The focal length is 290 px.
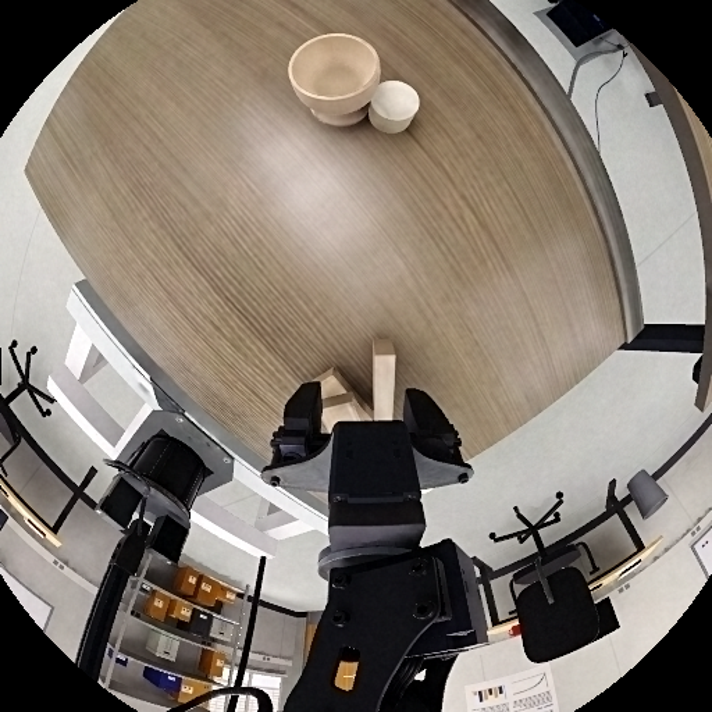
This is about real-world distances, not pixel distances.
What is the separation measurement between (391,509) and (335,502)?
0.02 m

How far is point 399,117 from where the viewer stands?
0.412ft

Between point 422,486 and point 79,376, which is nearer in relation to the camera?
point 422,486

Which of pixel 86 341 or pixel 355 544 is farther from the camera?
pixel 86 341

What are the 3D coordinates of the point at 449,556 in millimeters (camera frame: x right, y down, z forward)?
(26, 57, 64)

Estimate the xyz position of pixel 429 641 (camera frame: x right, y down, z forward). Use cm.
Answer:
(1.8, 7.1, 4.4)

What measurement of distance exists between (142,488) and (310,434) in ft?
0.77

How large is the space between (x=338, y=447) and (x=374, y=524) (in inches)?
1.26

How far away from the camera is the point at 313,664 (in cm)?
4.4

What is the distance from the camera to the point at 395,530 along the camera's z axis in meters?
0.07

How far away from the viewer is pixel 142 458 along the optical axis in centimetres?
25.1

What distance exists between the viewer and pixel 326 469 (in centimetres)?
12.0

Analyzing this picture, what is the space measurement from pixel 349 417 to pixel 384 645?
0.18 meters

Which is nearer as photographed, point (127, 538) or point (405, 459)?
point (405, 459)

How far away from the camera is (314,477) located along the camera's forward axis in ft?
0.40

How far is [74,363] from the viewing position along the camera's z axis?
292 millimetres

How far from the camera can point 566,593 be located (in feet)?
2.97

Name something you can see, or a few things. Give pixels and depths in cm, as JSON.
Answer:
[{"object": "small off-white cylinder", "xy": [392, 104], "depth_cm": 12.2}, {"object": "wooden goblet", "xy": [320, 74], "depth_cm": 10.9}, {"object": "light wooden block", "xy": [385, 402], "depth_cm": 21.6}]
